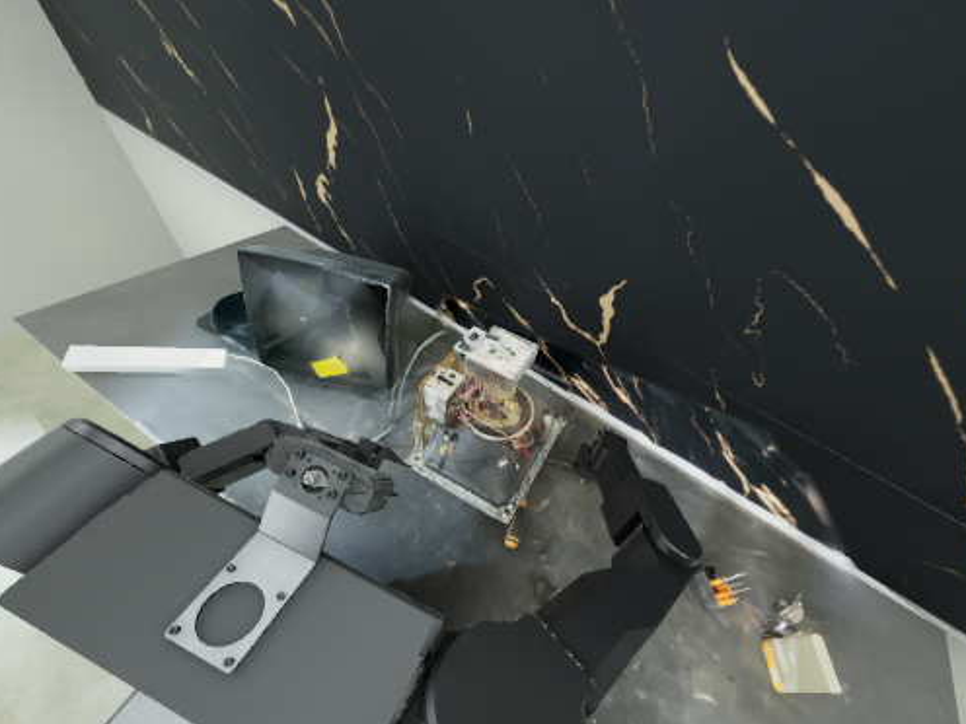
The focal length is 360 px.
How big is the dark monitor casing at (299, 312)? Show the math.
True span ≈ 35.5 cm
Edges: (245, 303), (395, 328)
Span in pixels = sqrt((395 - 245)^2 + (328 - 303)^2) = 152 px
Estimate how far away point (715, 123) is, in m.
0.57
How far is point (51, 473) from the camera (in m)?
0.28
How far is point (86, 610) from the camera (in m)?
0.24
